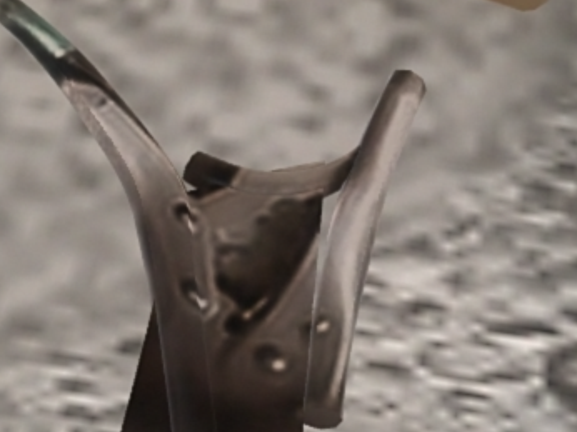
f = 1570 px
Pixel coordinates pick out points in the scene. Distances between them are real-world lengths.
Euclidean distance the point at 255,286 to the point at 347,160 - 5.6 cm
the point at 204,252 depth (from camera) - 47.9 cm
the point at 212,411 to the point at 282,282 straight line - 5.0 cm
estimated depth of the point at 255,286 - 47.3 cm
